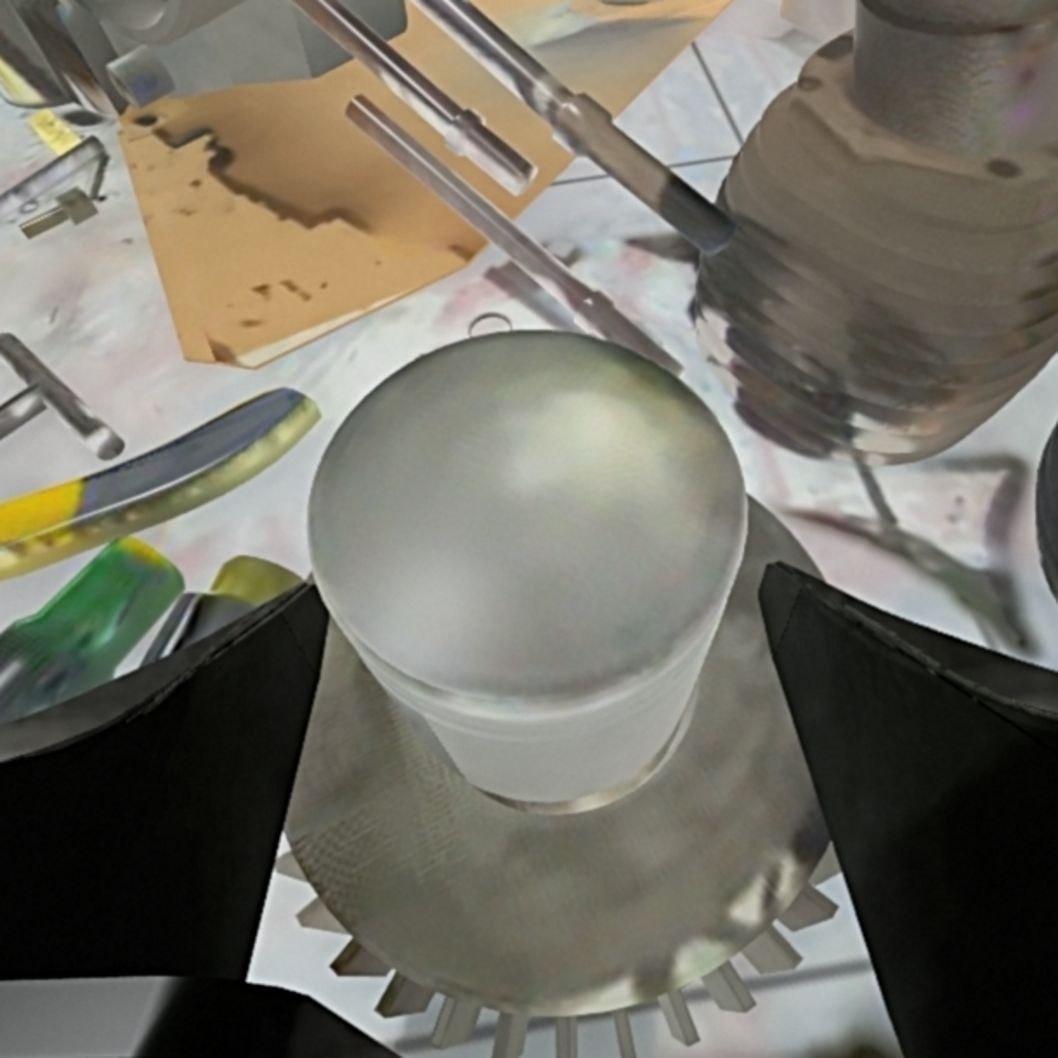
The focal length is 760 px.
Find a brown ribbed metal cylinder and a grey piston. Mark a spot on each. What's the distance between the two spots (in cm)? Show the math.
Brown ribbed metal cylinder: at (913, 177), depth ≈ 20.4 cm
Grey piston: at (588, 488), depth ≈ 9.7 cm
Gap in the image plane ≈ 12.3 cm
Depth gap = 20.4 − 9.7 = 10.7 cm
Straight-line distance = √(gap in the image plane² + depth gap²) = √(12.3² + 10.7²) = 16.3 cm
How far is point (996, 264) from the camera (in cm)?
20.0
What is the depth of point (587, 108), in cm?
19.0
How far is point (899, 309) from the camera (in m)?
0.211
